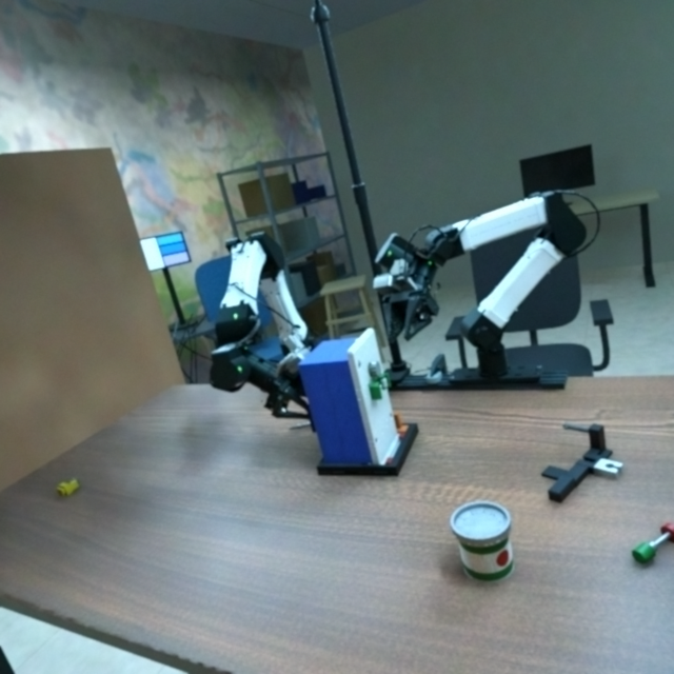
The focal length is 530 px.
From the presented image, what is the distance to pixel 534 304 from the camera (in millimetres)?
2464

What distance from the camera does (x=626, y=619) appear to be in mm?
575

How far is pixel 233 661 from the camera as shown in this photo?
644 millimetres

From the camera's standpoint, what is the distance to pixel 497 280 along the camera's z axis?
8.222ft

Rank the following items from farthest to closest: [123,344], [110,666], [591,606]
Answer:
[110,666]
[123,344]
[591,606]

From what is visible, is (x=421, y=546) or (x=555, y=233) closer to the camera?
(x=421, y=546)

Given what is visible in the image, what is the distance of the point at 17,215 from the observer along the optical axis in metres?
1.358

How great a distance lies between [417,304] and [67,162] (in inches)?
43.39

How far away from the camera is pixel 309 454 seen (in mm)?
1095

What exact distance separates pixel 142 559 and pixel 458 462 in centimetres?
55.7

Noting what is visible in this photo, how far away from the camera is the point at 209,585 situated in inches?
30.94

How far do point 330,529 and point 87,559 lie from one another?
433 mm

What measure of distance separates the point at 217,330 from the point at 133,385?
2.405 ft

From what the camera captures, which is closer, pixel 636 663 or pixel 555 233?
pixel 636 663

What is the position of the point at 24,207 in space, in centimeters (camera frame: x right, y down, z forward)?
(-80.3, -33.2, 137.6)

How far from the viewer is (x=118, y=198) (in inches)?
64.29

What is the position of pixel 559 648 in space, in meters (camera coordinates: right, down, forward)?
(0.234, 0.327, 0.562)
